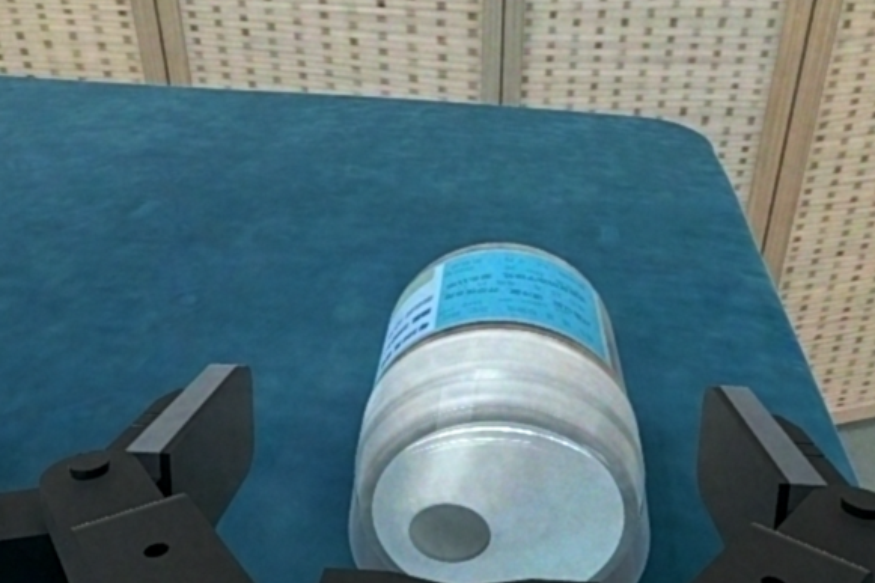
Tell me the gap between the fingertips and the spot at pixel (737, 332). 0.190 m
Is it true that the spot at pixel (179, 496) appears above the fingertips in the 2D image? No
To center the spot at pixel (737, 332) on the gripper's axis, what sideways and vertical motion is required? Right: 0.102 m; down: 0.037 m
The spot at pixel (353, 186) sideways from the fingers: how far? Left: 0.077 m
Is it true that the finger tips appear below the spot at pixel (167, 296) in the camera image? Yes
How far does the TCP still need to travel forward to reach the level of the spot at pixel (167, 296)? 0.170 m
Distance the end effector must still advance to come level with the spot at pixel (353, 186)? 0.290 m
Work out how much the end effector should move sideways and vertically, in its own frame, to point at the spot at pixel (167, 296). Left: 0.137 m; down: 0.029 m
